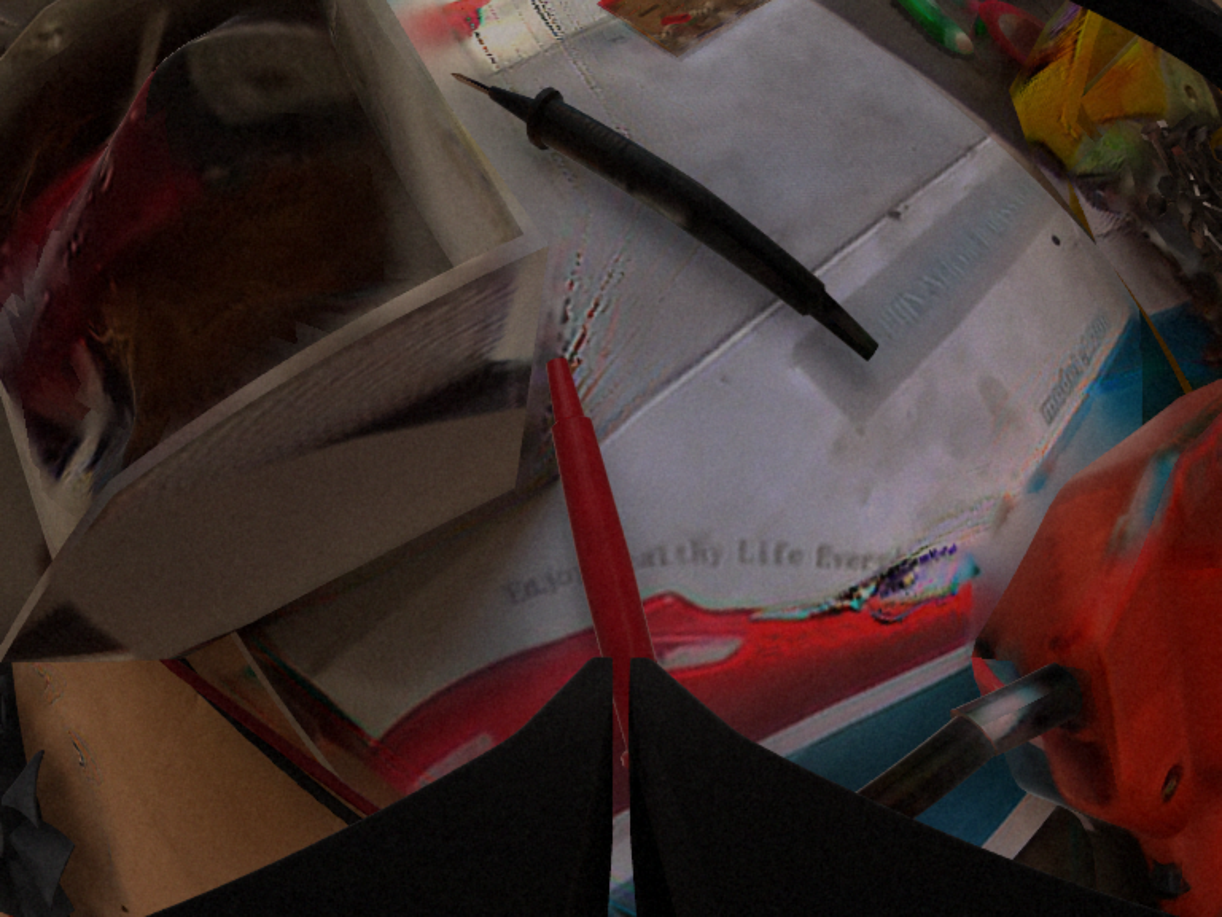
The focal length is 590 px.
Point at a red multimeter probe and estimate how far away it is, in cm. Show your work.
Position in the image: (595, 518)
Edges: (579, 566), (629, 554)
Size in pixels = √((629 − 579)² + (566 − 554)²) = 51 px
Real size ≈ 1.1 cm
Distance from the camera = focal length × real size ÷ size in pixels = 590 × 1.1 ÷ 51 = 12.7 cm
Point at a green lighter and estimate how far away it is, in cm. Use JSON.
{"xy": [947, 26], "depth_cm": 18.3}
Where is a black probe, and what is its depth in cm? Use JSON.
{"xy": [575, 124], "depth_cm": 14.2}
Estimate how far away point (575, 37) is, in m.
0.17
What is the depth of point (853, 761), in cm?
11.9
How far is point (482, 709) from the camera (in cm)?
12.3
